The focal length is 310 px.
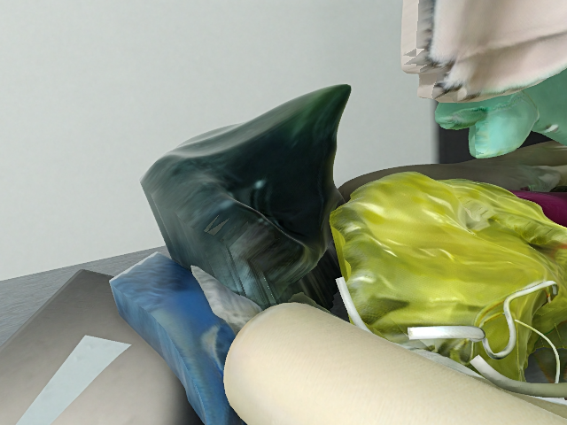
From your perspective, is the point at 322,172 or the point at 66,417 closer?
the point at 66,417

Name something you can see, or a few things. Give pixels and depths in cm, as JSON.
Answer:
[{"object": "blue folded slab", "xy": [178, 312], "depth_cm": 19.5}, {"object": "white cord", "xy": [481, 367], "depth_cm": 13.2}, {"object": "pale grey scrap", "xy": [60, 387], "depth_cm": 18.2}]

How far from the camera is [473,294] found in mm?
180

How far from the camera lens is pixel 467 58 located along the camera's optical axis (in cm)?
19.5

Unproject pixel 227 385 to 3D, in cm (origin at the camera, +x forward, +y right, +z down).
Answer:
(14.0, -2.5, 7.7)

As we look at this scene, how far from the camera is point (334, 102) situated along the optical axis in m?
0.216

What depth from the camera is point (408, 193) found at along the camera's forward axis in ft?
0.873

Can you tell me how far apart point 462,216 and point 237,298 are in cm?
19.4

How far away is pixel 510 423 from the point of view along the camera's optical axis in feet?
0.300

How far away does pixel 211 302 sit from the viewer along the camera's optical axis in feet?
0.694

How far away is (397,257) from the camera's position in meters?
0.198

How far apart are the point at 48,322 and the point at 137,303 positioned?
11.3 cm

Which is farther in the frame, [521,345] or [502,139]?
[502,139]

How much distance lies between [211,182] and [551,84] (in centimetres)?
28.4

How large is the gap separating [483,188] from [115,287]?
31.9 cm

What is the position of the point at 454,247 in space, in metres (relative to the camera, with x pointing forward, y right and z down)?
(0.212, 0.115, 0.024)

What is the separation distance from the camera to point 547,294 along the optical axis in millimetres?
210

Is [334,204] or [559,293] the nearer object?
[559,293]
